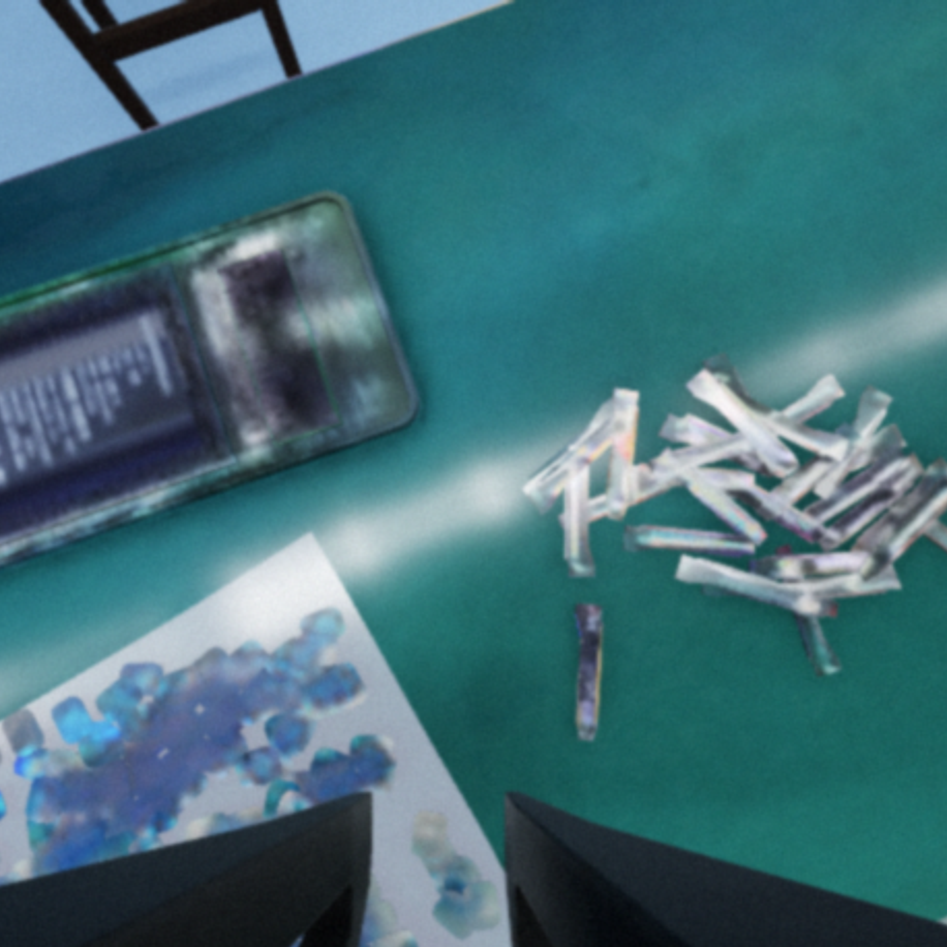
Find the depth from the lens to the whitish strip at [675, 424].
It's roughly 132 millimeters from the lens.

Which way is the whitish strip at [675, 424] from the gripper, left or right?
Right, no doubt.

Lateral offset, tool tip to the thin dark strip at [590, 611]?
41 millimeters to the right.

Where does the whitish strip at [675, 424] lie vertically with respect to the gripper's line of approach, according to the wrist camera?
Estimate: 85 millimeters up.

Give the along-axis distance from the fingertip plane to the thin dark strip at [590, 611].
46 millimeters or so.

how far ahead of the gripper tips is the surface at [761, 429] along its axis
Around 39 millimeters to go.

